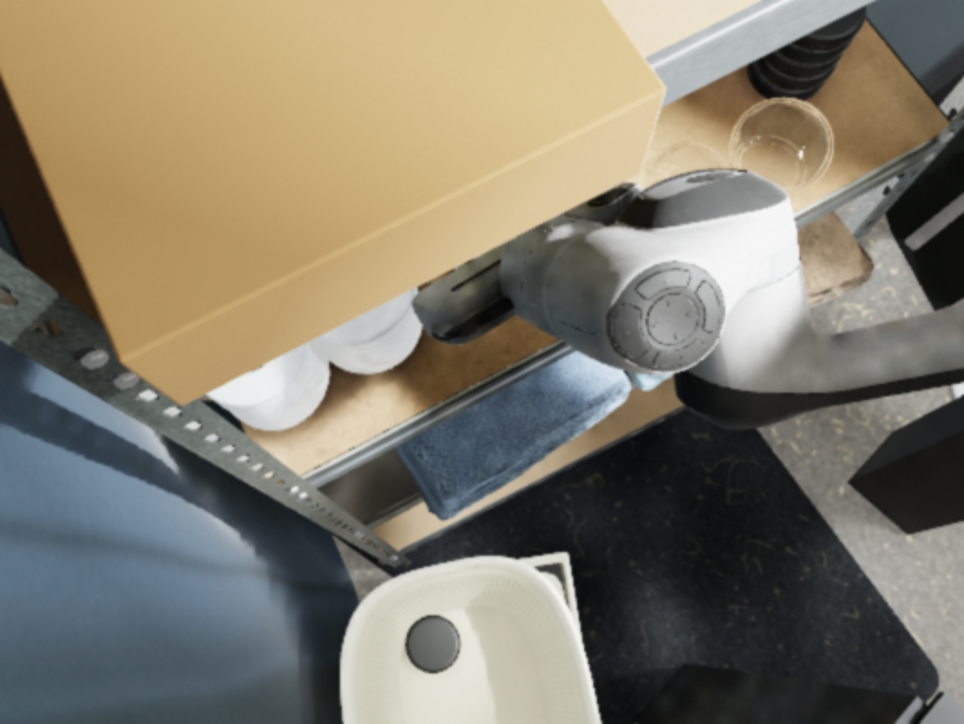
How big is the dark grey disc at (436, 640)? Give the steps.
Physical size ~ 7.8 cm
Edge pixels: (413, 664), (453, 624)
Size in pixels = sqrt((453 - 413)**2 + (664 - 624)**2) = 57 px
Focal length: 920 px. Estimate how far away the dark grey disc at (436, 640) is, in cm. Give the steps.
Distance = focal length * physical size / size in pixels = 920 * 7.8 / 57 = 125.9 cm
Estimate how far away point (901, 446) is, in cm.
161.0
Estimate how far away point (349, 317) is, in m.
0.42
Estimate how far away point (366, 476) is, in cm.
124.0
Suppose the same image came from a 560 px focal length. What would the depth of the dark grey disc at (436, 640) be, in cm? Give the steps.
Distance = focal length * physical size / size in pixels = 560 * 7.8 / 57 = 76.6 cm
